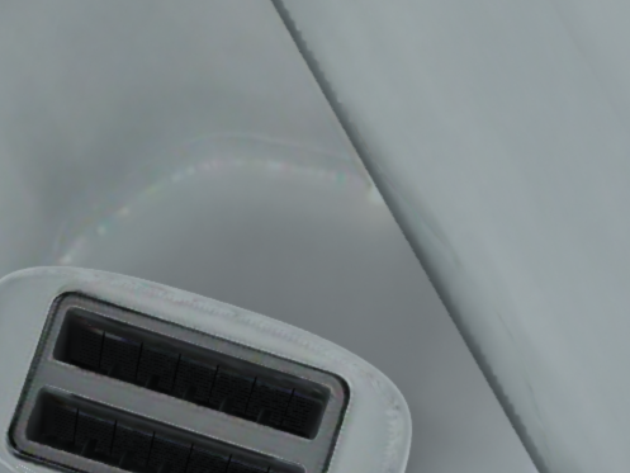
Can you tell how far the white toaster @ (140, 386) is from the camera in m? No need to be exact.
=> 1.6 m
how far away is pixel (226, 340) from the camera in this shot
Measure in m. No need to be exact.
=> 1.6 m
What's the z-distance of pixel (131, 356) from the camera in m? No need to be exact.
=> 1.7 m
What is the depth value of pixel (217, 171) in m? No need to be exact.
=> 1.8 m
